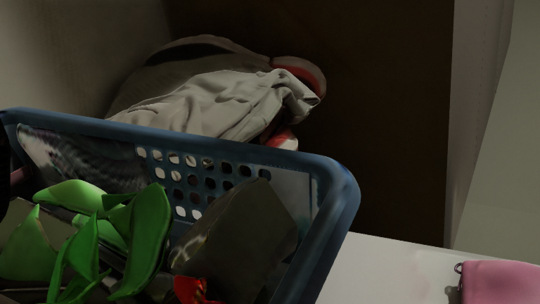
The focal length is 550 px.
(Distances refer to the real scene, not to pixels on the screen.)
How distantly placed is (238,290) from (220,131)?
38.5 centimetres

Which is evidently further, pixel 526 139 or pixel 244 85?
pixel 526 139

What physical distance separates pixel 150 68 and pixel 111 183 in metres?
0.52

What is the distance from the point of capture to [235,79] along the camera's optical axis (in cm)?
72.9

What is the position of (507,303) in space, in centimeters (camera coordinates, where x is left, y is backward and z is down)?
(-11.6, -26.7, 7.4)

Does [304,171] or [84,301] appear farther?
[304,171]

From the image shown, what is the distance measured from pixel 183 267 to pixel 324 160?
3.65 inches

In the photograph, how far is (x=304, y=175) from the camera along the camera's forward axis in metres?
0.30

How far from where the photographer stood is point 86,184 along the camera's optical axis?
0.35m

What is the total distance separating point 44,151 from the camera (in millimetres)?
389

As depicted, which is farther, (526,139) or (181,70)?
(526,139)

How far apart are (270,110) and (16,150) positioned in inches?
12.51

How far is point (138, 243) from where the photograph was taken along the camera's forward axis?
0.29m

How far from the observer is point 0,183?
0.809ft

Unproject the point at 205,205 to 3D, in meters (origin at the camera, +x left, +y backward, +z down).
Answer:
(0.041, -0.344, 0.034)

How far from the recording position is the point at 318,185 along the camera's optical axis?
0.977 ft

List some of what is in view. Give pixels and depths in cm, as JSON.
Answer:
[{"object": "bright green cloth", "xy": [131, 222], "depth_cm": 30.7}]

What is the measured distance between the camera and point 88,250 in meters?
0.28
